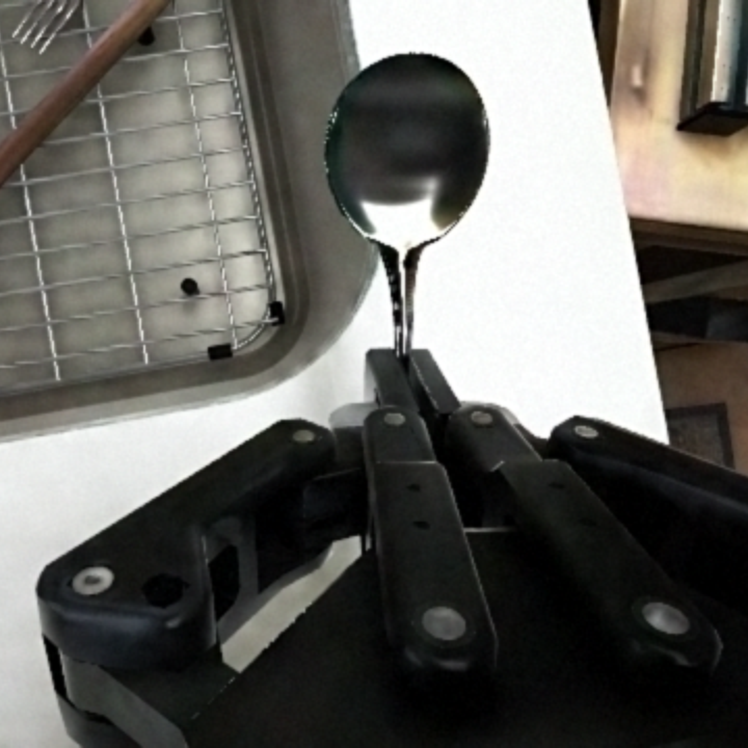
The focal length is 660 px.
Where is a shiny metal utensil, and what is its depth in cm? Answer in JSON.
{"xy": [420, 102], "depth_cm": 15.5}
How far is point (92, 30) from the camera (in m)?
0.446
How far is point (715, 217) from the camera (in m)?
0.452
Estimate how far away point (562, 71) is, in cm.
24.0
